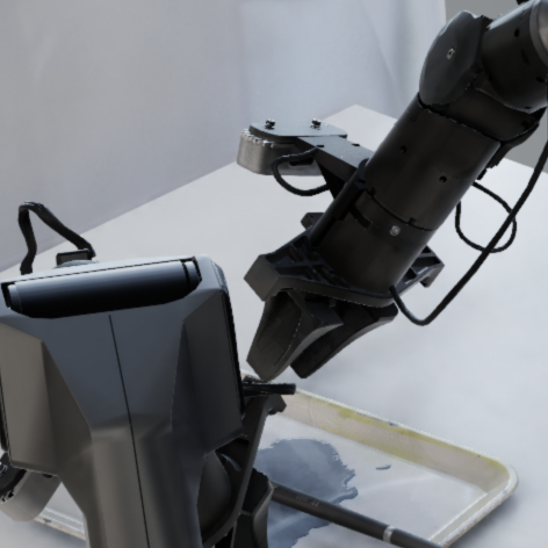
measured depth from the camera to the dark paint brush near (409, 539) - 1.55m
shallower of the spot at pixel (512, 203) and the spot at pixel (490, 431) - the spot at pixel (490, 431)
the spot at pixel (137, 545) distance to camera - 1.03m
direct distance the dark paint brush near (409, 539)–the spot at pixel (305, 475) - 0.12m
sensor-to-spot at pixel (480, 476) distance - 1.64m
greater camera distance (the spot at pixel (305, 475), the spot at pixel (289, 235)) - the spot at pixel (289, 235)
